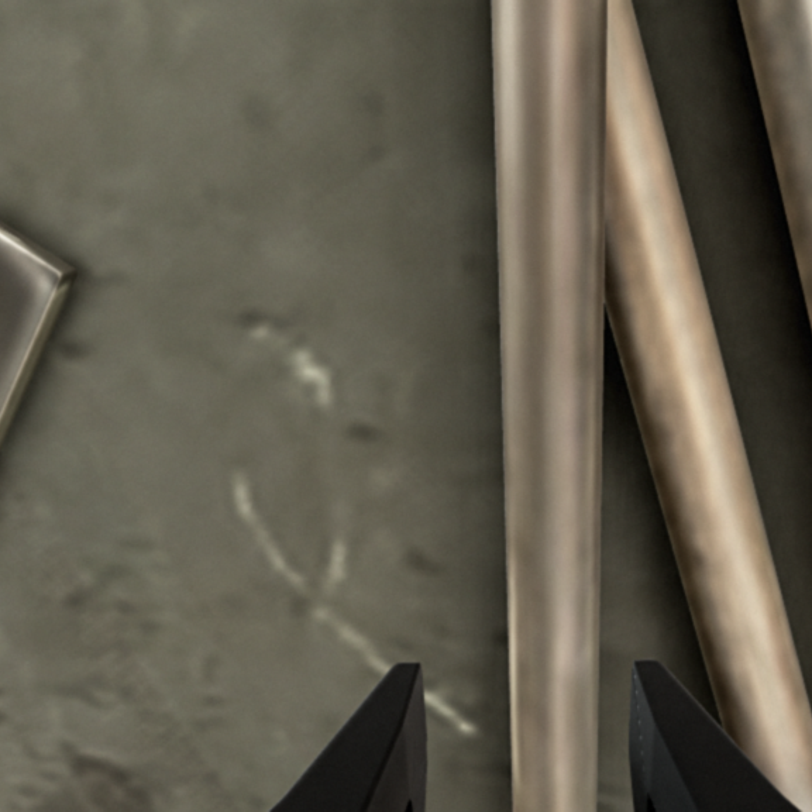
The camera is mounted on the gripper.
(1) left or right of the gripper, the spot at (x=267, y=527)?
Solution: That's left.
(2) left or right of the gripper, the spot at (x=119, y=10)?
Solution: That's left.
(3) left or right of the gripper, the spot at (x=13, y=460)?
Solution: That's left.
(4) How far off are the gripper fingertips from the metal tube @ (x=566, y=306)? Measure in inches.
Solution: The fingertips are 1.8 in from the metal tube @ (x=566, y=306).
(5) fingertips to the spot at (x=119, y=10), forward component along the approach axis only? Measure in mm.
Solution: Around 68 mm to go.
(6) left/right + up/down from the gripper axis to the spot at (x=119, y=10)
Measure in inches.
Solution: Aligning the claw with the spot at (x=119, y=10) in the gripper's own frame takes 2.4 in left and 2.8 in up.
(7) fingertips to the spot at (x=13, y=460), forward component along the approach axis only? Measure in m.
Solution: It's 0.060 m.
